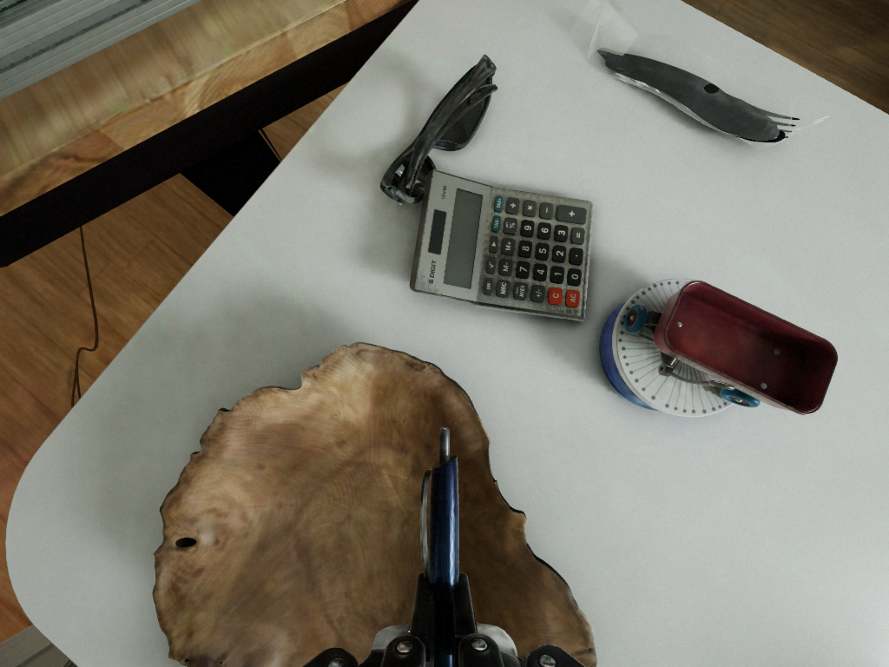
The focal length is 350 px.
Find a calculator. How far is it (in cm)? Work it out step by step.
Location: (465, 260)
Endpoints: (417, 232), (589, 259)
Size in pixels = sqrt((589 - 417)**2 + (259 - 232)**2) = 174 px
Physical size ~ 14.2 cm
Depth = focal length * physical size / size in pixels = 350 * 14.2 / 174 = 28.6 cm
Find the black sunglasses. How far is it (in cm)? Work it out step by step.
Location: (461, 128)
Endpoints: (428, 118), (464, 147)
Size in pixels = sqrt((464 - 428)**2 + (147 - 118)**2) = 46 px
Physical size ~ 3.9 cm
Depth = focal length * physical size / size in pixels = 350 * 3.9 / 46 = 29.7 cm
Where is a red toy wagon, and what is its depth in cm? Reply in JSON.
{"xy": [709, 339], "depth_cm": 22.8}
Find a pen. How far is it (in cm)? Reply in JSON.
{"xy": [444, 488], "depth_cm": 13.4}
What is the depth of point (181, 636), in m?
0.21
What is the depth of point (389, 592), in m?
0.25
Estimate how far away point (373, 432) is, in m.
0.26
